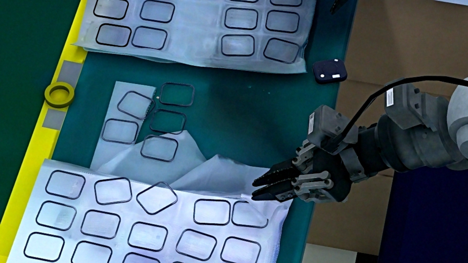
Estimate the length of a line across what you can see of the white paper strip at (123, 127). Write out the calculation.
Physical size ≈ 4.7 cm
Edge pixels: (103, 122), (138, 132)
Size in the image = √((138 − 103)² + (132 − 122)²) = 36 px
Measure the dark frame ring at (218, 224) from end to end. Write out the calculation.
Physical size ≈ 4.3 cm
Edge pixels: (193, 211), (230, 213)
Size in the image = √((230 − 193)² + (213 − 211)²) = 37 px
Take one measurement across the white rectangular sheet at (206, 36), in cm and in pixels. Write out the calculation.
Physical size ≈ 30.0 cm
Edge pixels: (78, 36), (308, 36)
Size in the image = 308 − 78 = 230 px
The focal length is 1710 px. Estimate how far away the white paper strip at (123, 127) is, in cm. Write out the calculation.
Depth = focal length × physical size ÷ size in the image = 1710 × 4.7 ÷ 36 = 223.2 cm
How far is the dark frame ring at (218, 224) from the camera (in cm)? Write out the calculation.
Depth = focal length × physical size ÷ size in the image = 1710 × 4.3 ÷ 37 = 198.7 cm
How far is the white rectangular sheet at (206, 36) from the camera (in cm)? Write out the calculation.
Depth = focal length × physical size ÷ size in the image = 1710 × 30.0 ÷ 230 = 223.0 cm
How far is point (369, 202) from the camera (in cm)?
283.0
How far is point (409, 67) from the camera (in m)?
2.545
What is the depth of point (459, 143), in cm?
183.3
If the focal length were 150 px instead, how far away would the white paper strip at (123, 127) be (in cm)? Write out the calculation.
Depth = focal length × physical size ÷ size in the image = 150 × 4.7 ÷ 36 = 19.6 cm
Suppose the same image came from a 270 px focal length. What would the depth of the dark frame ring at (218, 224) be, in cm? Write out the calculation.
Depth = focal length × physical size ÷ size in the image = 270 × 4.3 ÷ 37 = 31.4 cm
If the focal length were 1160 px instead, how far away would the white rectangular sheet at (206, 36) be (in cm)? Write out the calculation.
Depth = focal length × physical size ÷ size in the image = 1160 × 30.0 ÷ 230 = 151.3 cm
